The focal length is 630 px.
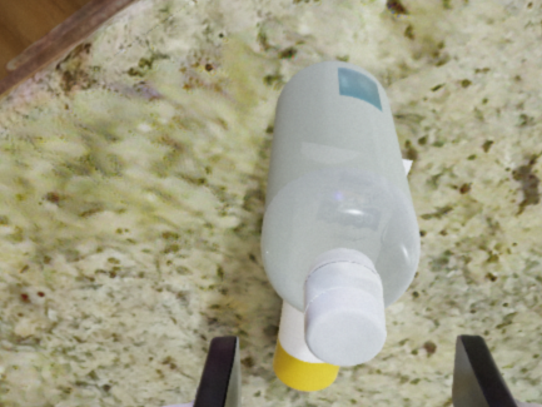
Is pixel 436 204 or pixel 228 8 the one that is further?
pixel 436 204

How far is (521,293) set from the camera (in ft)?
1.26

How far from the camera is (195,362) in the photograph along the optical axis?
434mm

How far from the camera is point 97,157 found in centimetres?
34.6

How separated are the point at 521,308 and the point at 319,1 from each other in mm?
234

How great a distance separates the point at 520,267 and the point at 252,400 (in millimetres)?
210

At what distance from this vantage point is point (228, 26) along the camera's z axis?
302 millimetres

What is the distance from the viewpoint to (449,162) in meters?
0.34

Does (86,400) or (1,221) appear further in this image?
(86,400)

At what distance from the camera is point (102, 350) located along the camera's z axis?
0.43 meters

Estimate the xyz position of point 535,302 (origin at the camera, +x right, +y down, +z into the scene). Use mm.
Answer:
(167, 63, 387)

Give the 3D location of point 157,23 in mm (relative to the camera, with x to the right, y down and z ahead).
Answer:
(-54, -86, 303)

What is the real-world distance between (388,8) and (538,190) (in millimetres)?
136

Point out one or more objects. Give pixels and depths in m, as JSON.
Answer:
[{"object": "plastic bottle", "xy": [327, 109], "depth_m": 0.257}]

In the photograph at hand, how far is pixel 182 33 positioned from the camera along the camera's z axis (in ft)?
1.00

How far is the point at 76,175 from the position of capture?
1.161 ft

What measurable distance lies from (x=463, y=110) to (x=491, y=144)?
0.086ft

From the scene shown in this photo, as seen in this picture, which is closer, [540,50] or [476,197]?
[540,50]
